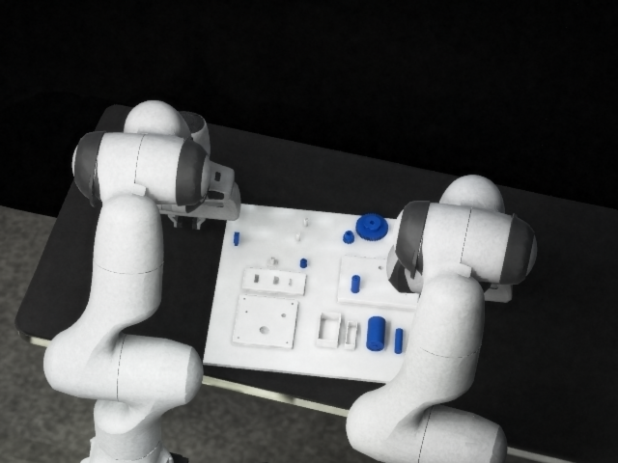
depth reading for the thick blue cylinder at (x=374, y=322) (m): 3.5
depth reading for point (x=351, y=269) (m): 3.6
depth reading for point (x=526, y=210) (m): 3.8
depth reading for point (x=369, y=403) (m): 3.0
depth reading for point (x=365, y=274) (m): 3.6
